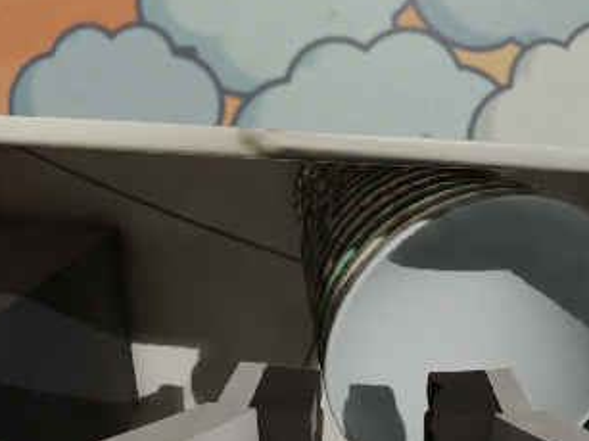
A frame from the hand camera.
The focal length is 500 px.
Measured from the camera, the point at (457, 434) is 3 inches away.
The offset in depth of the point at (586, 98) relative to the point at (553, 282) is -2 inches.
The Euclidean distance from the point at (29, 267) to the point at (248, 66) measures 9 inches.
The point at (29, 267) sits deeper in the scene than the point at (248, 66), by 7 inches.
